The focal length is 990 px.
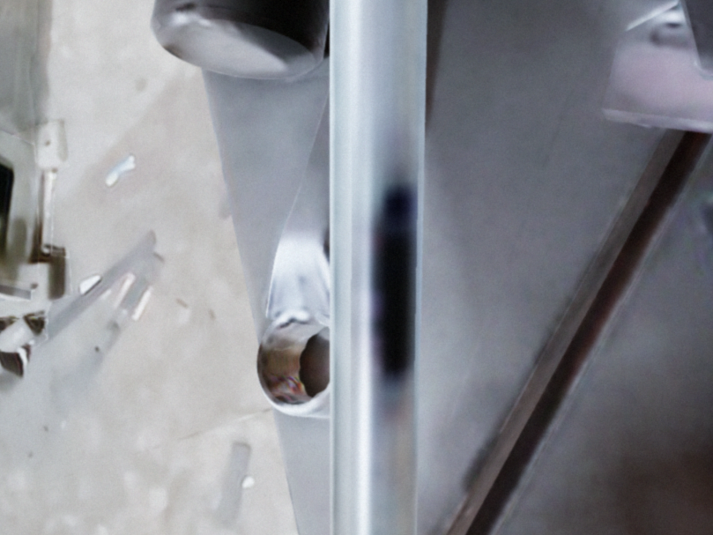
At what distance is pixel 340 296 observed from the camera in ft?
0.211

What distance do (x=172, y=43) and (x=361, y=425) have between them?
9.90 inches

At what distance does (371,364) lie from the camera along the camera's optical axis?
0.064m

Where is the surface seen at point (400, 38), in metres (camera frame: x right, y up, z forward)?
(0.003, 0.014, 0.060)

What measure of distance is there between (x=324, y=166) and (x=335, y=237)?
217mm

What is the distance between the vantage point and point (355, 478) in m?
0.066

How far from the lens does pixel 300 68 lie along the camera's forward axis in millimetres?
310

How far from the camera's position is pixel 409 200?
6.3 centimetres

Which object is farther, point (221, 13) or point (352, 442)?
point (221, 13)

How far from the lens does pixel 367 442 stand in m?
0.065

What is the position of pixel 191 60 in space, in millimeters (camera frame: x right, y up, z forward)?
(-52, 65, 312)

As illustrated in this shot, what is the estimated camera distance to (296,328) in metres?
0.292

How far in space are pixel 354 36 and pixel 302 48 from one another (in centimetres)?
23.8

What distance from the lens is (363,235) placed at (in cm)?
6.2

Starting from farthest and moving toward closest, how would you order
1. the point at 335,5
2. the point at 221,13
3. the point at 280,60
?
the point at 280,60 → the point at 221,13 → the point at 335,5

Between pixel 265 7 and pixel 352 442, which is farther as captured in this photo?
pixel 265 7

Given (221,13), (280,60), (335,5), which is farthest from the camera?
(280,60)

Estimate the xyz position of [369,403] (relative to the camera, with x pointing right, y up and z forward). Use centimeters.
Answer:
(0.1, -0.9, 6.5)

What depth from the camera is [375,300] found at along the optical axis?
6.3cm

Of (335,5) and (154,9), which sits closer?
(335,5)

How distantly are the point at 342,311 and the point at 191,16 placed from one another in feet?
0.745
